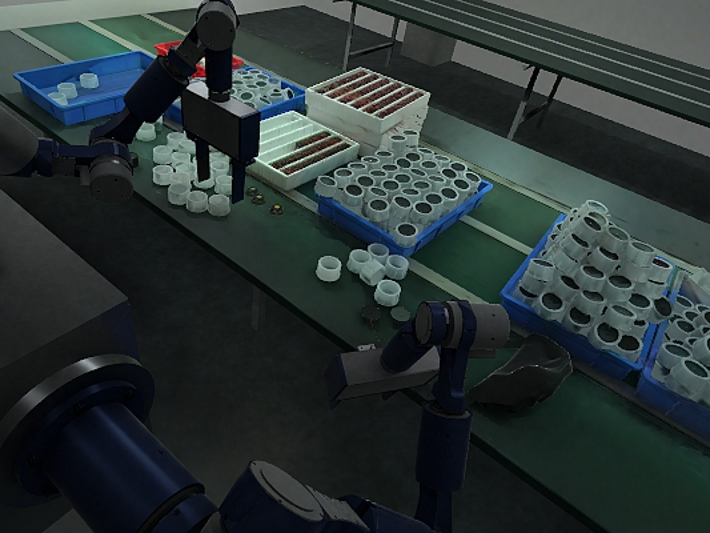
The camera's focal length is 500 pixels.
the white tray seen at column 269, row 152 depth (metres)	1.75
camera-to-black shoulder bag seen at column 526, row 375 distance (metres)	1.11
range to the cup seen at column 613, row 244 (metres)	1.24
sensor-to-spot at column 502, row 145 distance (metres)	2.22
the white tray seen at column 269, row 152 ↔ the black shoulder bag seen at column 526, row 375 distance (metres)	1.13
